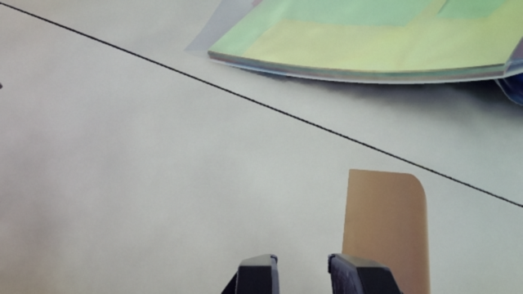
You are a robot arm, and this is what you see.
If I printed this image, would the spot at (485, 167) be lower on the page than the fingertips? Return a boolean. False.
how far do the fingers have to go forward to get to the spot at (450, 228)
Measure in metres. The spot at (450, 228) is 0.206 m ahead.
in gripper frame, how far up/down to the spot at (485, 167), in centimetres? Move 5.6 cm down.
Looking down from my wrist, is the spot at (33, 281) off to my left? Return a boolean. True
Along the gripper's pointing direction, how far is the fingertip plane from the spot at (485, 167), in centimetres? The spot at (485, 167) is 24.5 cm ahead.
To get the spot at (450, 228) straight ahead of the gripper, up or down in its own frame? You'd move down.
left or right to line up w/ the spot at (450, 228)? Should be right.
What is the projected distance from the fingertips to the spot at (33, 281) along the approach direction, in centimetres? Approximately 22.5 cm.
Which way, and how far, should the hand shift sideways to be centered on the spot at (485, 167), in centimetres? From here, 15.8 cm to the right.
